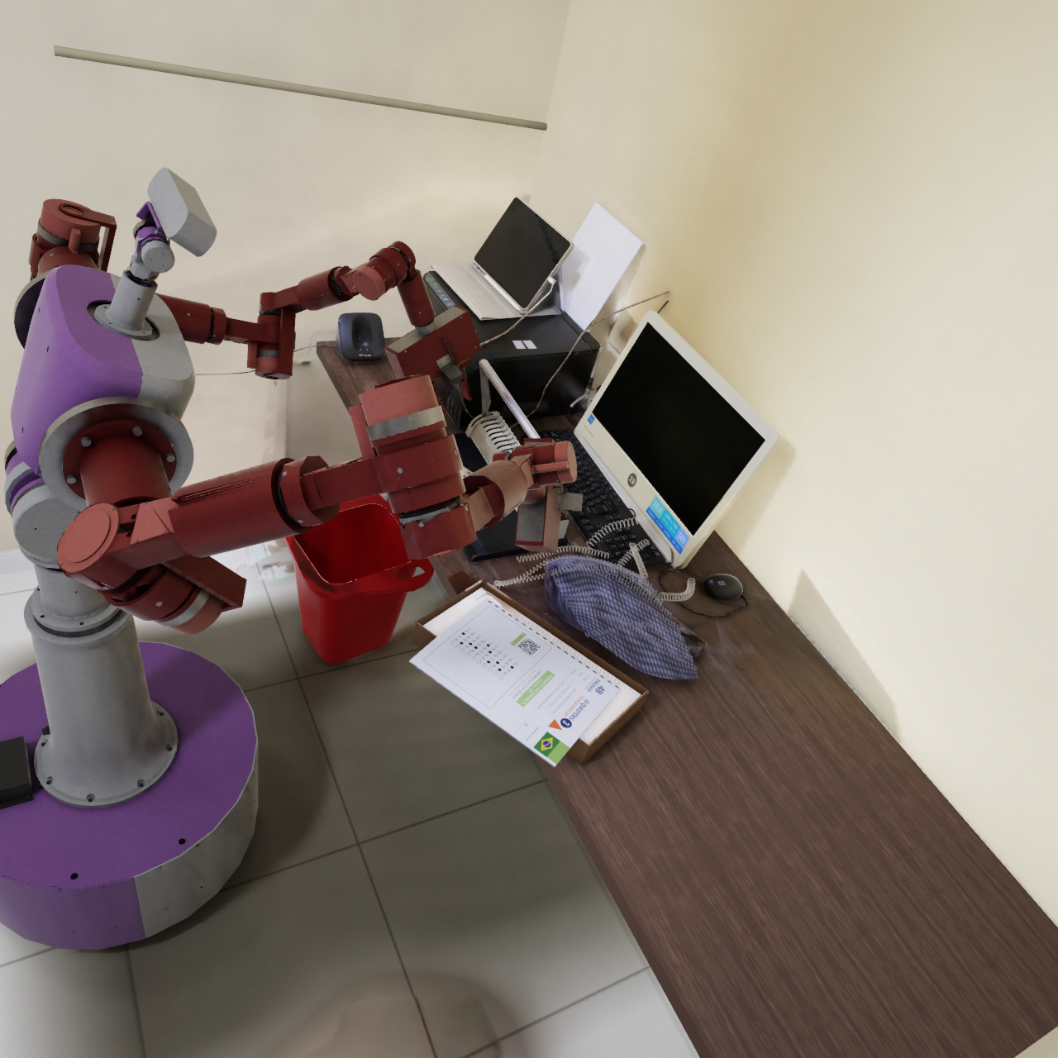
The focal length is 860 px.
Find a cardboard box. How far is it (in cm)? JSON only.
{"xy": [423, 636], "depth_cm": 138.7}
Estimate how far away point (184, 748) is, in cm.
172.2
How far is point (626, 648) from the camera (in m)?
1.43
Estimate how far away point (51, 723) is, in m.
1.53
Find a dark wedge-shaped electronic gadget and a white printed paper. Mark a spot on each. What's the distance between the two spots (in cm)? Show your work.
Dark wedge-shaped electronic gadget: pixel (363, 334), depth ≈ 201.7 cm
White printed paper: pixel (493, 684), depth ≈ 131.7 cm
Offset across the image ≈ 77.2 cm
Depth offset = 201.7 - 131.7 = 70.0 cm
Total distance = √(offset across the image² + depth offset²) = √(77.2² + 70.0²) = 104.2 cm
